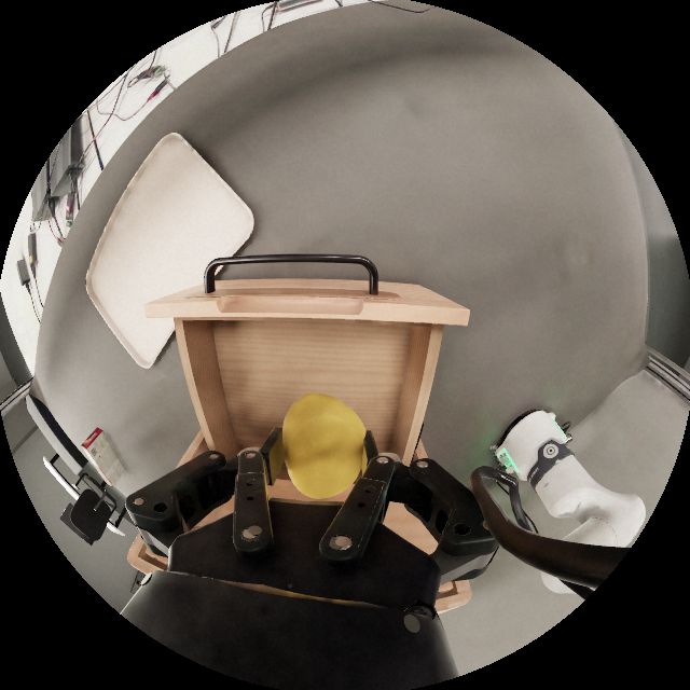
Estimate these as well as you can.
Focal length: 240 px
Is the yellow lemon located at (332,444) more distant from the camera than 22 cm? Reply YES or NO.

NO

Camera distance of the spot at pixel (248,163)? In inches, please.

10.0 in

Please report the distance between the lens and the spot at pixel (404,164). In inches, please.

10.3 in

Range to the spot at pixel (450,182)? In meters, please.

0.269 m

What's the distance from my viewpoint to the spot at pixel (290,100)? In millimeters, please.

214 mm

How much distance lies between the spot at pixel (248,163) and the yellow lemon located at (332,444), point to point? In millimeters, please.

361 mm

